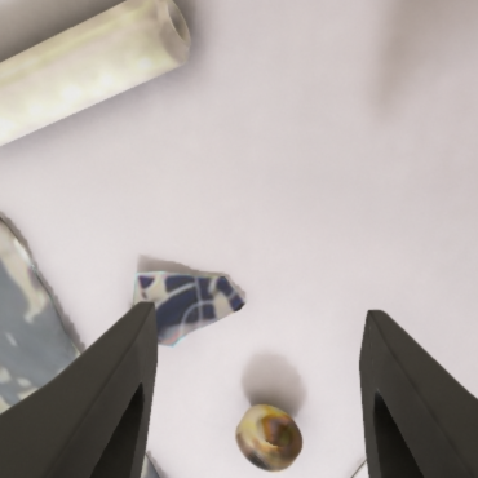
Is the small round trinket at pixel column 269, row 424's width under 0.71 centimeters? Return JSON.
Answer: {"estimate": false}
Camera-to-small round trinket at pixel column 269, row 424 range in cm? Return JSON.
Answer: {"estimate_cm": 16.9}
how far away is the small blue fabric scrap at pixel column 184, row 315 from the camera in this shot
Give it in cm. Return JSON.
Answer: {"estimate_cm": 16.3}
